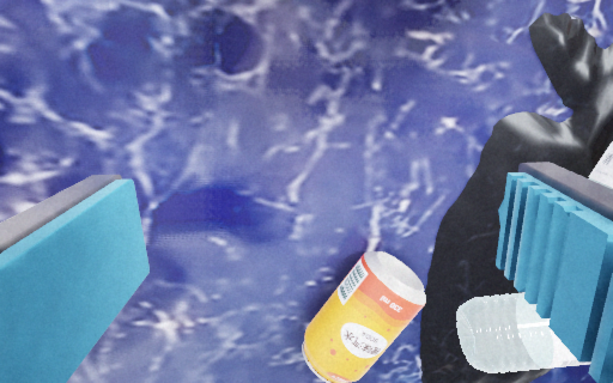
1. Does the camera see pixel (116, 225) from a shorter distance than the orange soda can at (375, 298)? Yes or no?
yes
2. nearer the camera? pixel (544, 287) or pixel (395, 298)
pixel (544, 287)
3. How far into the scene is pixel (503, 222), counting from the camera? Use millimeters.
80
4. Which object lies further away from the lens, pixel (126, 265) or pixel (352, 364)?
pixel (352, 364)
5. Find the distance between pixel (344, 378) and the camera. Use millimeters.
345
